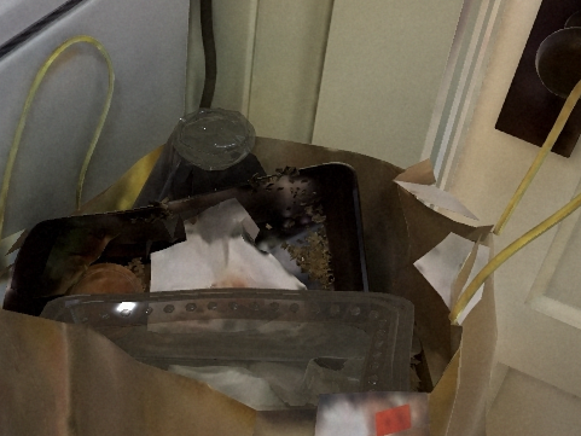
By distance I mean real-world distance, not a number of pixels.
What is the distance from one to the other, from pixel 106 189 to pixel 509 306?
1.416ft

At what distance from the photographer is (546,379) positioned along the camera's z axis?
3.155 ft

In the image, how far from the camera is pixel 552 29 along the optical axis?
2.346 feet

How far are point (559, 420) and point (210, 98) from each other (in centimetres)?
53.4

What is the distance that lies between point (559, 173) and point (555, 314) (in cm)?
17.0

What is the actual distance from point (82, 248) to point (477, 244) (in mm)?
276

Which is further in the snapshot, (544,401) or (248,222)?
(544,401)

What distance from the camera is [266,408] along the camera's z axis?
0.470m

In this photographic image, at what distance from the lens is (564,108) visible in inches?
16.59

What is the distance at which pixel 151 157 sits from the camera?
28.45 inches

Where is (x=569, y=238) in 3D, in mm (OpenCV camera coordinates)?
(250, 18, 852)

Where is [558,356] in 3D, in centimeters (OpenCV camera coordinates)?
(26.3, 13.6, 93.3)

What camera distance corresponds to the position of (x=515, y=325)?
933mm

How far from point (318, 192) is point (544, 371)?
17.70 inches

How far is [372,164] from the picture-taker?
0.618 metres

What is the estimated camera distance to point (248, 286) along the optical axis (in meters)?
0.603

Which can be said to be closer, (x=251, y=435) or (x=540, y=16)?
(x=251, y=435)

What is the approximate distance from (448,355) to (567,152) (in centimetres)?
25.4

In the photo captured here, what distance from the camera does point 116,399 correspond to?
40.5 cm

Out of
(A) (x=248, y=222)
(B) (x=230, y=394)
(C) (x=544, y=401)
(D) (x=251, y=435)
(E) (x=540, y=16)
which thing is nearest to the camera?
(D) (x=251, y=435)

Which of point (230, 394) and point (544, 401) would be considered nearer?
point (230, 394)

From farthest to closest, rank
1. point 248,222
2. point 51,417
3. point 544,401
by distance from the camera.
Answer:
point 544,401
point 248,222
point 51,417

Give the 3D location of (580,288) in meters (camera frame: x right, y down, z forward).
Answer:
(0.269, 0.065, 0.883)
